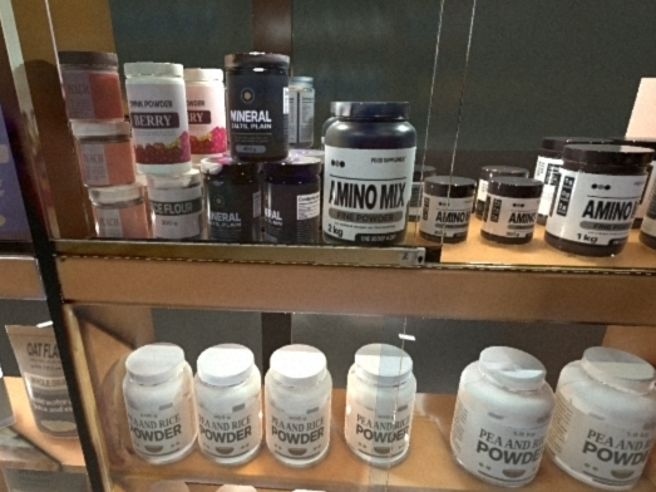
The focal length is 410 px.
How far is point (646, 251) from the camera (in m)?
0.731
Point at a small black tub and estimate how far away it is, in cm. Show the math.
Location: (502, 221)
Endpoints: (505, 244), (513, 198)
Apparent span = sqrt((513 - 505)**2 + (244 - 198)**2) = 47 px
Real span ~ 8.6 cm
Distance = focal length * real span / apparent span = 410 * 8.6 / 47 = 75.0 cm
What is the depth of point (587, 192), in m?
0.668
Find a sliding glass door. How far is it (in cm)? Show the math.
Location: (459, 16)
Endpoints: (431, 86), (463, 90)
Apparent span = sqrt((463 - 431)**2 + (90 - 86)**2) = 32 px
Real span ~ 4.6 cm
Distance = focal length * real span / apparent span = 410 * 4.6 / 32 = 58.9 cm
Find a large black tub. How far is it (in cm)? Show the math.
Location: (596, 222)
Endpoints: (584, 257), (605, 163)
Apparent span = sqrt((605 - 584)**2 + (257 - 163)**2) = 96 px
Real span ~ 15.8 cm
Distance = focal length * real span / apparent span = 410 * 15.8 / 96 = 67.5 cm
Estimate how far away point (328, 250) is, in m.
0.663
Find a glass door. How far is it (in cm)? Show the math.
Location: (262, 487)
Endpoints: (100, 457), (388, 469)
Apparent span = sqrt((388 - 100)**2 + (469 - 457)**2) = 288 px
Real span ~ 61.5 cm
Distance = focal length * real span / apparent span = 410 * 61.5 / 288 = 87.6 cm
